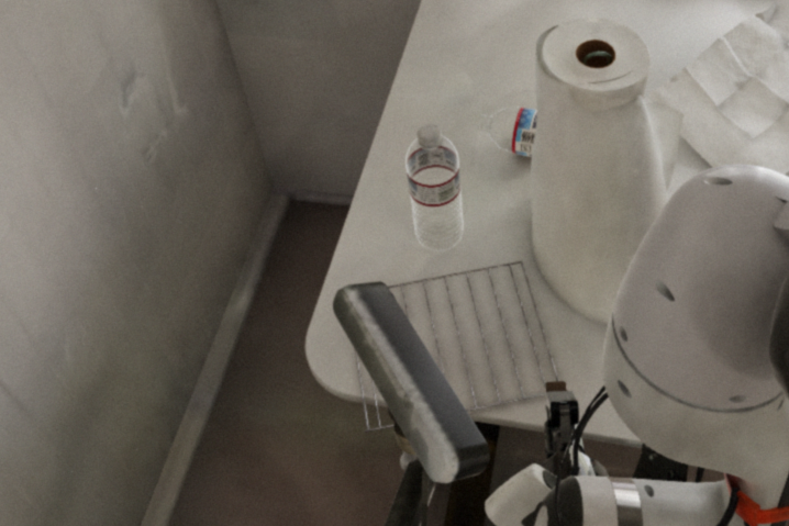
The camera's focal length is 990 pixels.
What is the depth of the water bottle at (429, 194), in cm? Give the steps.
Physical span ≈ 6.2 cm
Opposite edges: (411, 196), (461, 191)
Apparent span = sqrt((461 - 411)^2 + (196 - 191)^2) = 50 px
Depth = focal length * physical span / apparent span = 990 * 6.2 / 50 = 122.8 cm
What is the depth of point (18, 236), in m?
1.364
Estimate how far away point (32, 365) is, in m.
1.439
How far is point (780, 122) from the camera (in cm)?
135.4
